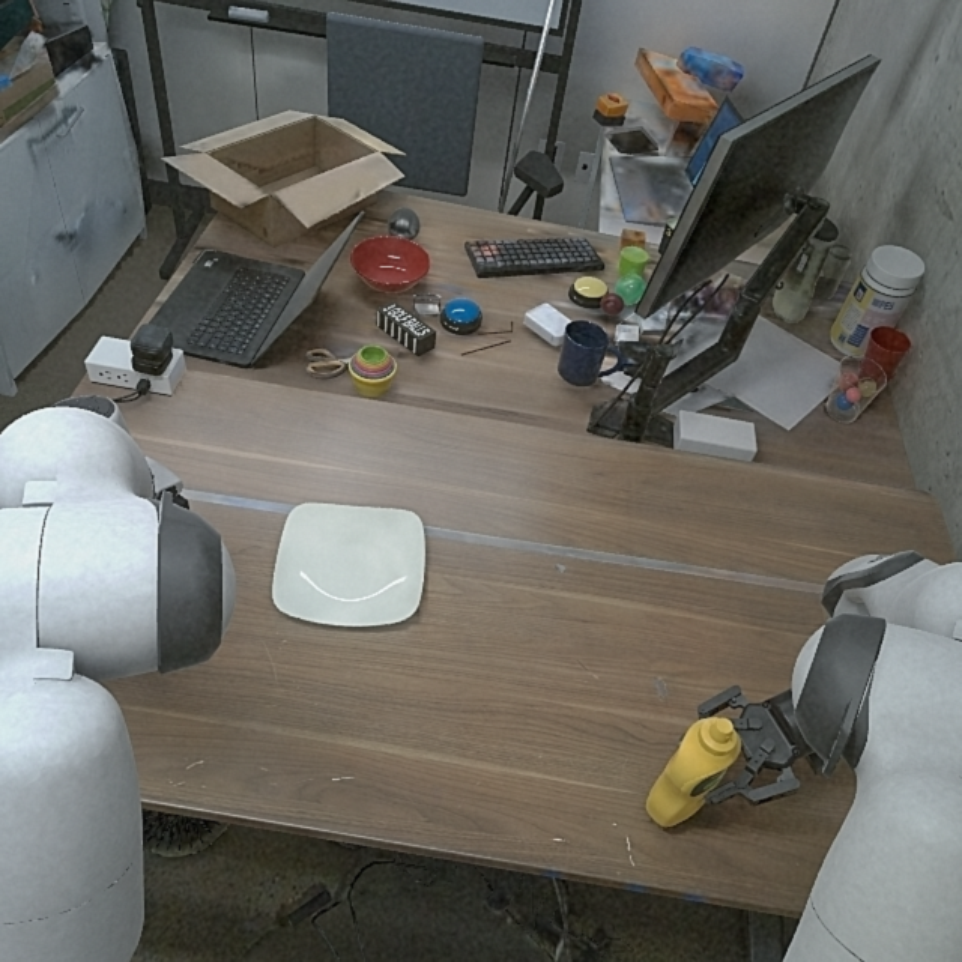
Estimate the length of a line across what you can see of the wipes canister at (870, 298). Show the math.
True size ≈ 10.8 cm
Opposite edges: (852, 288), (900, 315)
Size in pixels = √((900 − 852)² + (315 − 288)²) = 55 px
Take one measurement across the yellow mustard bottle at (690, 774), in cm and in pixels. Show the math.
True size ≈ 6.2 cm
Opposite edges: (669, 761), (713, 788)
Size in pixels = √((713 − 669)² + (788 − 761)²) = 52 px
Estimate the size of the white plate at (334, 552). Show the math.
True size ≈ 21.1 cm
Opposite edges: (276, 560), (423, 571)
Size in pixels = √((423 − 276)² + (571 − 560)²) = 147 px
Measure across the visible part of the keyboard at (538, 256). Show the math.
True size ≈ 29.3 cm
Opposite edges: (469, 259), (598, 254)
Size in pixels = √((598 − 469)² + (259 − 254)²) = 129 px
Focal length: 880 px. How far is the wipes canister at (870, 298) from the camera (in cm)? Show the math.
Depth = focal length × true size ÷ size in pixels = 880 × 10.8 ÷ 55 = 172.8 cm
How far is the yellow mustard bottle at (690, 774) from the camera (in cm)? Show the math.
Depth = focal length × true size ÷ size in pixels = 880 × 6.2 ÷ 52 = 104.9 cm
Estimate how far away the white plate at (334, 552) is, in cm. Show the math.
Depth = focal length × true size ÷ size in pixels = 880 × 21.1 ÷ 147 = 126.3 cm
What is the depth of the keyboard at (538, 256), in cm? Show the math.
Depth = focal length × true size ÷ size in pixels = 880 × 29.3 ÷ 129 = 199.9 cm
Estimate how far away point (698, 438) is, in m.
1.56
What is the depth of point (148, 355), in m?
1.41
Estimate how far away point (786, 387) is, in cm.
175.0
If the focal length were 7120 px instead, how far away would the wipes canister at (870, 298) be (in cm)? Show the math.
Depth = focal length × true size ÷ size in pixels = 7120 × 10.8 ÷ 55 = 1398.1 cm
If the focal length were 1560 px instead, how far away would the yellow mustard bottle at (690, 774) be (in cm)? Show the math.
Depth = focal length × true size ÷ size in pixels = 1560 × 6.2 ÷ 52 = 186.0 cm
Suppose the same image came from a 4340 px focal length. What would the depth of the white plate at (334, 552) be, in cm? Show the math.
Depth = focal length × true size ÷ size in pixels = 4340 × 21.1 ÷ 147 = 623.0 cm
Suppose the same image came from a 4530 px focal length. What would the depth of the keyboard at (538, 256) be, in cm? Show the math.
Depth = focal length × true size ÷ size in pixels = 4530 × 29.3 ÷ 129 = 1028.9 cm
